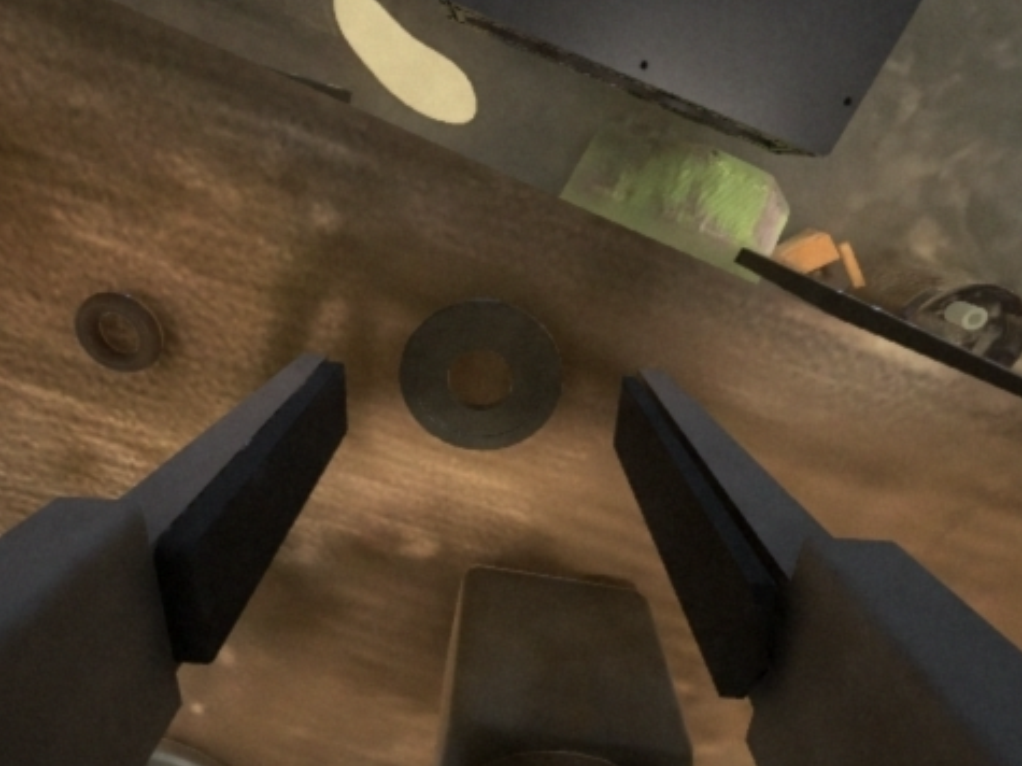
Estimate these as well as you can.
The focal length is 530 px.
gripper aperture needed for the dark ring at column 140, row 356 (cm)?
1.4 cm

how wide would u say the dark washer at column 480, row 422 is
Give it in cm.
2.8 cm

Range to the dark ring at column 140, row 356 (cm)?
9.0 cm

